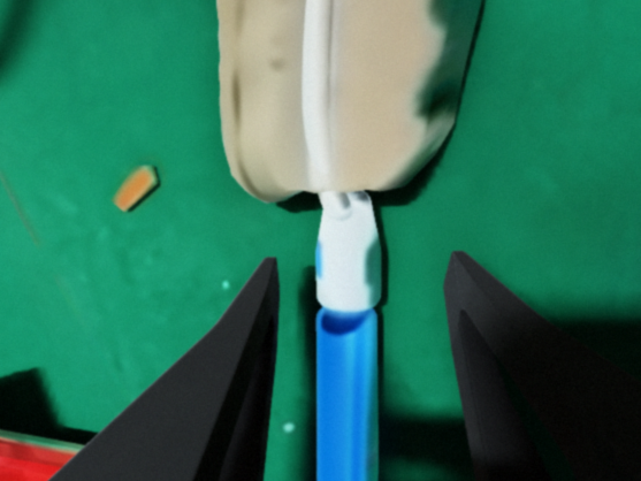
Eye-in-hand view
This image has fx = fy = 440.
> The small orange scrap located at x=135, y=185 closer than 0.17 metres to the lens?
Yes.
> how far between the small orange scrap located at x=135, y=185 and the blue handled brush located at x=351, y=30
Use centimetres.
8.0 centimetres.
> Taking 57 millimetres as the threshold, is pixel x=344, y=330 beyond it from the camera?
Yes.
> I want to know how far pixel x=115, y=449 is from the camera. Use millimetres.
57 millimetres.
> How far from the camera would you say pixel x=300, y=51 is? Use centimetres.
10.2 centimetres.
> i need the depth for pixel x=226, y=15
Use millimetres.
107 millimetres.
